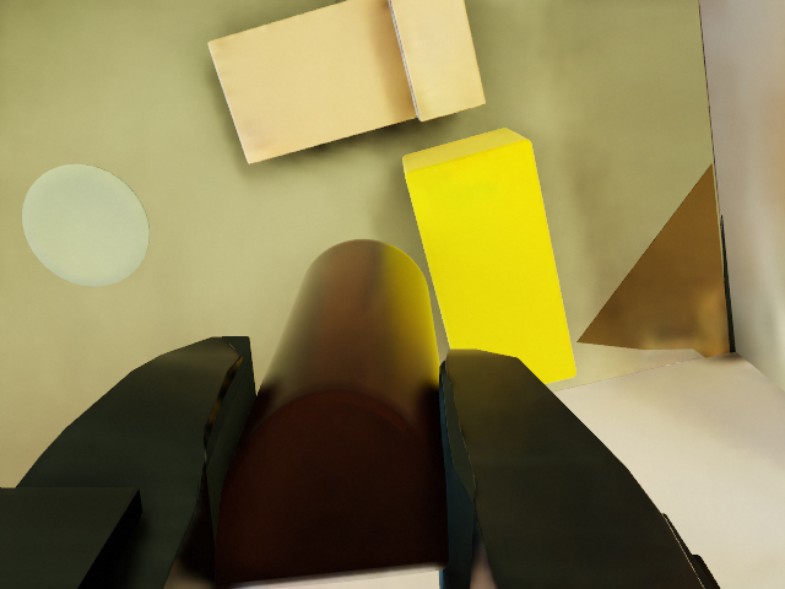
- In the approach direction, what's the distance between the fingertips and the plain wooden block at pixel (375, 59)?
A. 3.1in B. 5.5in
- A
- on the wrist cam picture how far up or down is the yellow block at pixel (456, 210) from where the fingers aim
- 0.6in up
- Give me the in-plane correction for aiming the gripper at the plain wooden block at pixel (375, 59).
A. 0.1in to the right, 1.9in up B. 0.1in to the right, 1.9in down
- A
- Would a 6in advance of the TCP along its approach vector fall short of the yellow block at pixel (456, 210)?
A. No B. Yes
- A
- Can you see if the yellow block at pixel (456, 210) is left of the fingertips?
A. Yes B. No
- B
